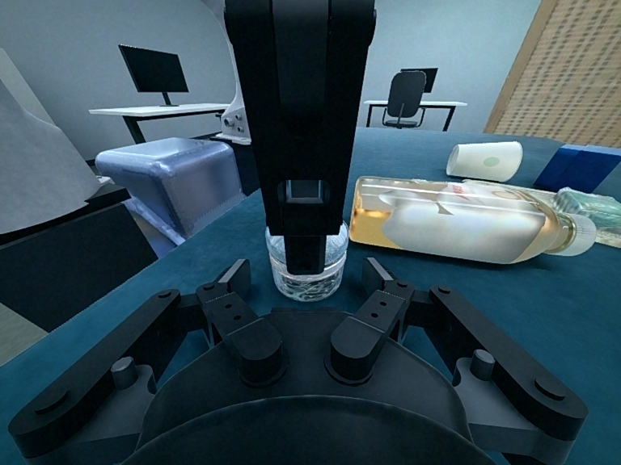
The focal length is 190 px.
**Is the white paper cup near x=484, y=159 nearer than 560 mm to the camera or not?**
Yep.

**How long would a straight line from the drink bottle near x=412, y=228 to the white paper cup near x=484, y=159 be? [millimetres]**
278 mm.

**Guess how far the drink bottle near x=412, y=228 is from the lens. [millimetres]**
163 mm.

